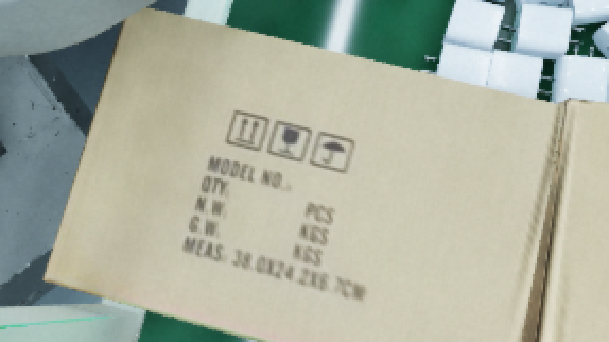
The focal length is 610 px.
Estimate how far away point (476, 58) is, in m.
0.529
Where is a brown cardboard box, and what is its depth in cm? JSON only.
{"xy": [374, 196], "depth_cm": 48.4}
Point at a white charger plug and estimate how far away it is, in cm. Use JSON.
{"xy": [506, 64], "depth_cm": 52.6}
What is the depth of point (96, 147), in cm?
51.0
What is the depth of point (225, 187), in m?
0.496
